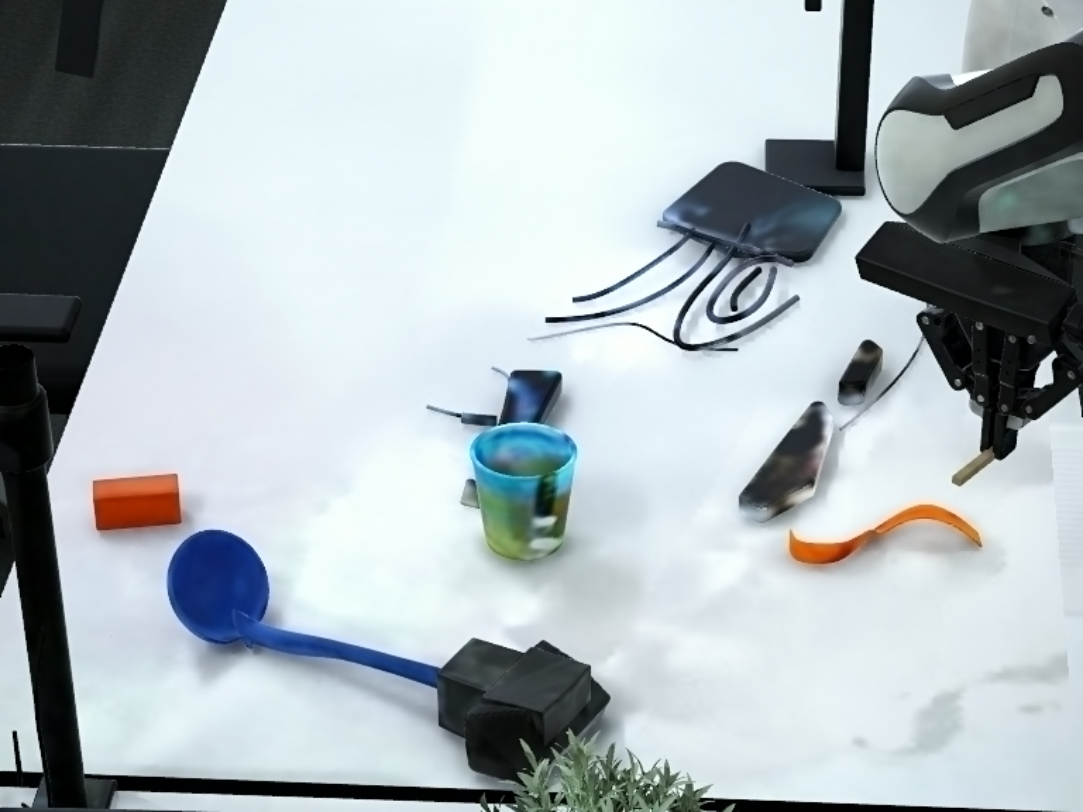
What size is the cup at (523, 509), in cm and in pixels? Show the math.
Actual span: about 9.7 cm
Edge pixels: (523, 422), (523, 560)
Span in the image = 560 - 422 = 138 px
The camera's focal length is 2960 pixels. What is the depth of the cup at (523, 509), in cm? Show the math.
Depth = focal length * actual span / span in the image = 2960 * 9.7 / 138 = 208.1 cm
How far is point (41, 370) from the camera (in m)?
2.727
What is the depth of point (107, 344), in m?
2.318
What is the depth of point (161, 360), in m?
2.298
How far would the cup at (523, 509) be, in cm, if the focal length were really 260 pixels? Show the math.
Depth = focal length * actual span / span in the image = 260 * 9.7 / 138 = 18.3 cm
